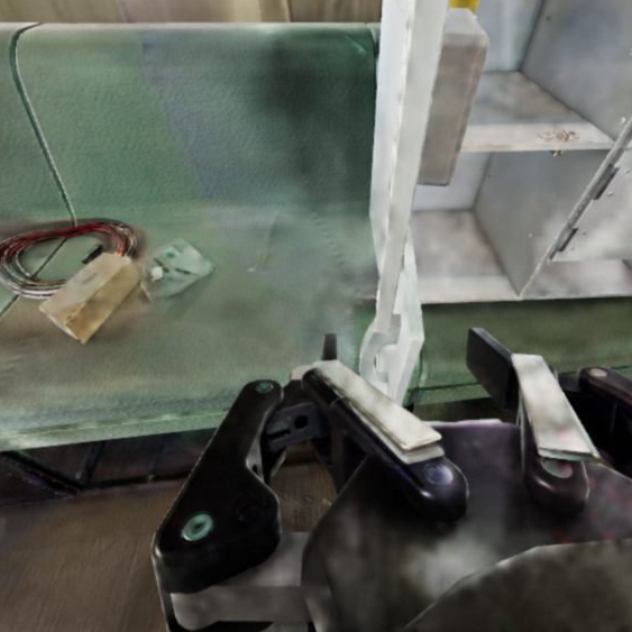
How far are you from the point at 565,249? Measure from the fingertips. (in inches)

17.5 inches

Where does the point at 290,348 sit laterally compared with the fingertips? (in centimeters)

left 10.9 centimeters

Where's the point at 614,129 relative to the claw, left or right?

right

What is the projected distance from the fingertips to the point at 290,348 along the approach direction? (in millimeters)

349 millimeters

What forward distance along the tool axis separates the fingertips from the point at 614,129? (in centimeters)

22.9 centimeters

